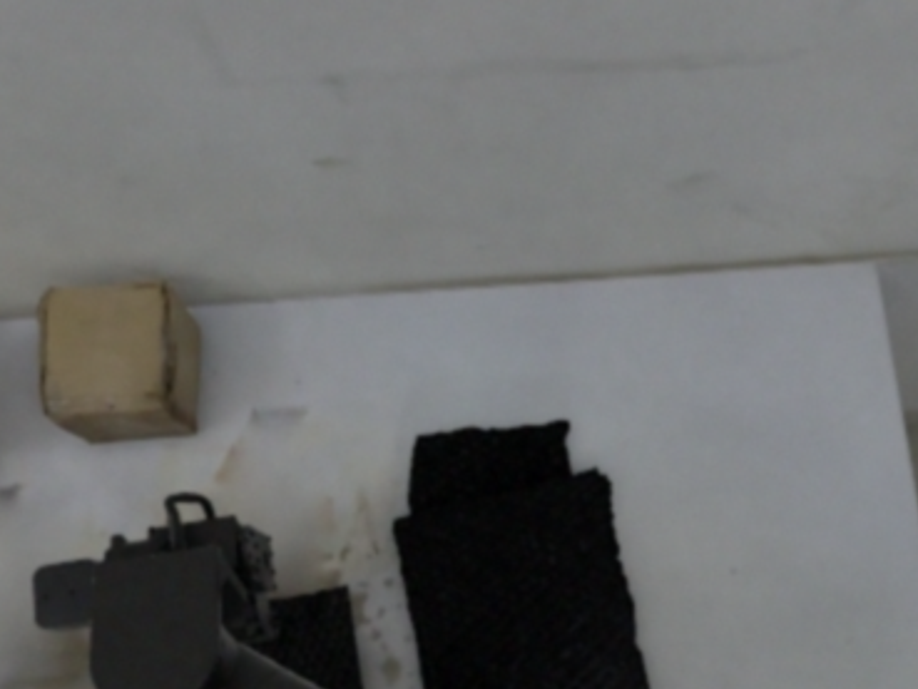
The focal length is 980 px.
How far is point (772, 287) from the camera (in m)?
1.049
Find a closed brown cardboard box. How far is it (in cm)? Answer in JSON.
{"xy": [143, 339], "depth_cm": 90.6}
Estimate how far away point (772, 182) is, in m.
0.879
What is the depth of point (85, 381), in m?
0.891
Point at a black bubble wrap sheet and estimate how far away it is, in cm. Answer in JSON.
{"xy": [553, 650], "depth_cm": 94.0}
